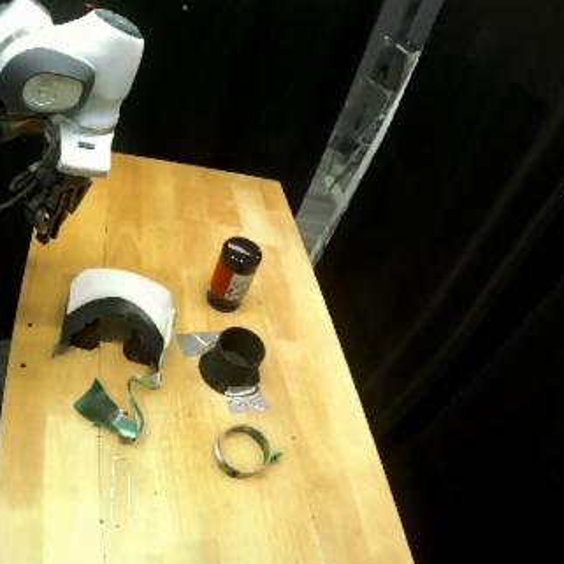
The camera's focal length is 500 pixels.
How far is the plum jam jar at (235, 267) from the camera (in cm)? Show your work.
Physical span ≈ 13.3 cm
Edge pixels: (220, 307), (247, 239)
Span in the image = √((247 - 220)² + (307 - 239)²) = 73 px
Distance = focal length · physical span / span in the image = 500 · 13.3 / 73 = 91.1 cm
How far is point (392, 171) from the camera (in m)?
1.238
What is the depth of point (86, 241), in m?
0.933
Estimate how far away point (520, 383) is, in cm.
82.2
